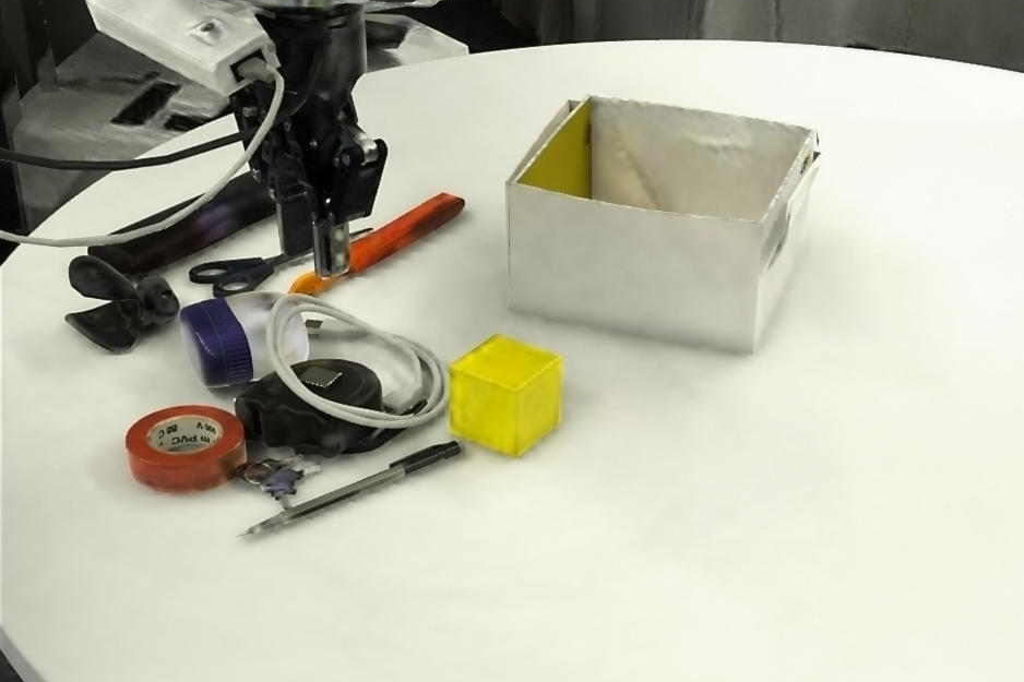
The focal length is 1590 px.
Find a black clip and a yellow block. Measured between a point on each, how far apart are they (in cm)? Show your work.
Black clip: at (100, 282), depth: about 101.9 cm
Yellow block: at (521, 407), depth: about 94.2 cm
Offset in the image plane: about 28.9 cm
Depth offset = 101.9 - 94.2 = 7.7 cm
Total distance = sqrt(offset in the image plane^2 + depth offset^2) = sqrt(28.9^2 + 7.7^2) = 29.9 cm
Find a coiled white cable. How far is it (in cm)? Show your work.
Location: (275, 354)
Edge pixels: (266, 331), (444, 408)
Apparent size = sqrt((444 - 266)^2 + (408 - 331)^2) = 194 px
True size: about 11.6 cm
Depth = focal length * true size / apparent size = 1590 * 11.6 / 194 = 95.1 cm
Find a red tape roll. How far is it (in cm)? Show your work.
Location: (157, 465)
Edge pixels: (126, 455), (245, 443)
Apparent size = sqrt((245 - 126)^2 + (455 - 443)^2) = 120 px
True size: about 6.5 cm
Depth = focal length * true size / apparent size = 1590 * 6.5 / 120 = 86.1 cm
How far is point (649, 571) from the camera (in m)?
0.875
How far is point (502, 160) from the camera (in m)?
1.336
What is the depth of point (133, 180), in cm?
125.1
